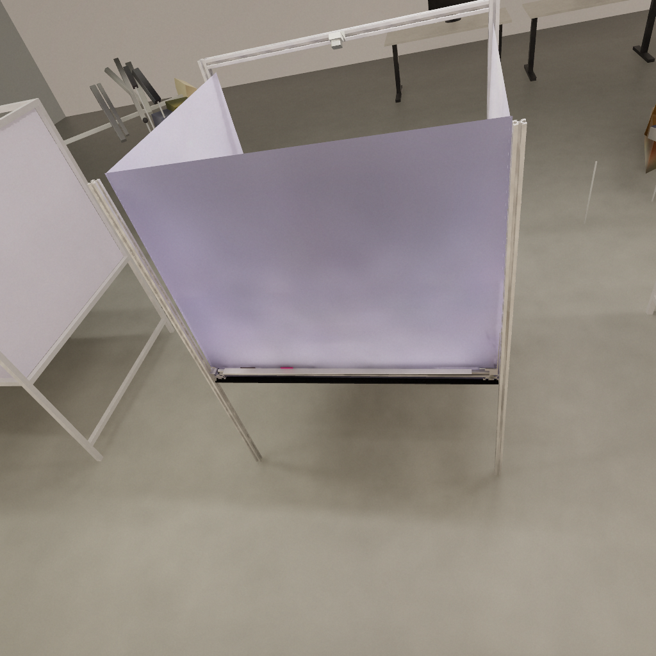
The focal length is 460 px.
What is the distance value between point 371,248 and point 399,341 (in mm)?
424

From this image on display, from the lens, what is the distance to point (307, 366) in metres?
1.968

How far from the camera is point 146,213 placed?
156.5cm

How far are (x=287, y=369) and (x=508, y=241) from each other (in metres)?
1.051

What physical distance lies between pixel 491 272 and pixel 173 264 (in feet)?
3.643

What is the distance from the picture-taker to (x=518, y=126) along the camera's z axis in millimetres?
1123

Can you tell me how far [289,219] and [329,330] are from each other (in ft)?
1.621

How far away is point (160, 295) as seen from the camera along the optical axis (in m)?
1.758

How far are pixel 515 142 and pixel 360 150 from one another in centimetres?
40.1

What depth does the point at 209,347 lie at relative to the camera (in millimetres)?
2003

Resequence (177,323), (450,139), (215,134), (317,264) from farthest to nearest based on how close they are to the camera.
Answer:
(215,134) → (177,323) → (317,264) → (450,139)

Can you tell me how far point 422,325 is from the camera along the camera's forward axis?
1688mm

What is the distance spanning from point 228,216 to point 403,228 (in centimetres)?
56.7

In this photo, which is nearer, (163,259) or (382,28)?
(163,259)

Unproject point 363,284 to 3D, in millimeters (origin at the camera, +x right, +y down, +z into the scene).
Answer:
(123, -152, 1608)

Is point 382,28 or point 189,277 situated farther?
point 382,28

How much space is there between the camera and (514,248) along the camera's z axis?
1.352 m

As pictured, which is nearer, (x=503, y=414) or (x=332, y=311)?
(x=332, y=311)

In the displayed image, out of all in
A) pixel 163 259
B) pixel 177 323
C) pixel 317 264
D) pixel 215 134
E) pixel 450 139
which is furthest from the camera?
pixel 215 134

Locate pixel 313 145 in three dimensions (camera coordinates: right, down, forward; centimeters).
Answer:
(-4.0, -51.3, 130.1)

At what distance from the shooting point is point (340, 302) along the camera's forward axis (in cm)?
168.6

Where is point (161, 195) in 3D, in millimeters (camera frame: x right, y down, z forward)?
(-541, -431, 1503)

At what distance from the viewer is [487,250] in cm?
143.2
